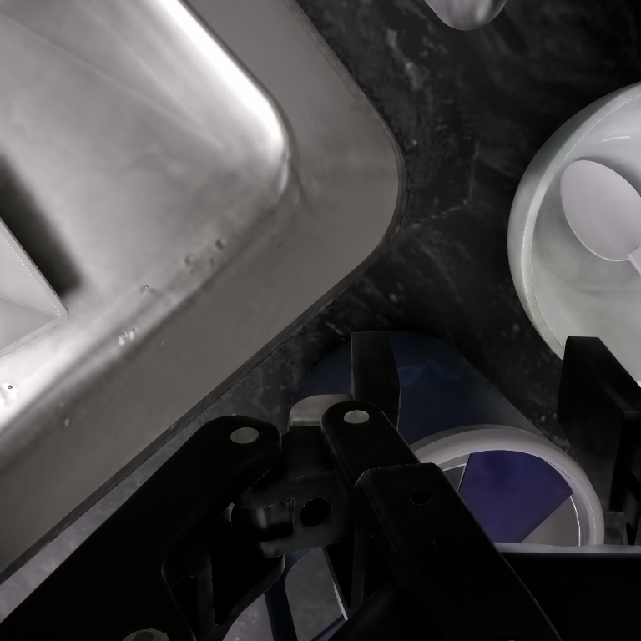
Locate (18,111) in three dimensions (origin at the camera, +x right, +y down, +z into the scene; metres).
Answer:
(-0.161, -0.112, 0.396)

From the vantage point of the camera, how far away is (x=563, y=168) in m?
0.301

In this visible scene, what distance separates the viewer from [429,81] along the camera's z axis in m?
0.287

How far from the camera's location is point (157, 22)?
39.3 cm

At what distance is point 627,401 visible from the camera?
0.452 ft

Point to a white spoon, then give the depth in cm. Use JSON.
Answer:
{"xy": [615, 236], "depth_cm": 30.2}

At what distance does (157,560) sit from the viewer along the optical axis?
91 millimetres

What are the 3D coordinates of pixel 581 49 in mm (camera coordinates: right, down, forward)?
(104, -108, 295)

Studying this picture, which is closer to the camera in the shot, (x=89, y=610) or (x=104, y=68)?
(x=89, y=610)

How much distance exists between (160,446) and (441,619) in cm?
24.9

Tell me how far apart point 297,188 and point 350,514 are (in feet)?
1.017

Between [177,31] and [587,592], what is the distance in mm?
375

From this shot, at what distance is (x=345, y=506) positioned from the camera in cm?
12.4

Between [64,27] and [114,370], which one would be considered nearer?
[64,27]

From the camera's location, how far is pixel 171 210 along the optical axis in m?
0.423

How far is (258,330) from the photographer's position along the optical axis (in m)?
0.344

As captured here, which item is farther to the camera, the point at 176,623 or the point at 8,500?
the point at 8,500

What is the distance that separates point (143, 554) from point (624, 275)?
28.2 centimetres
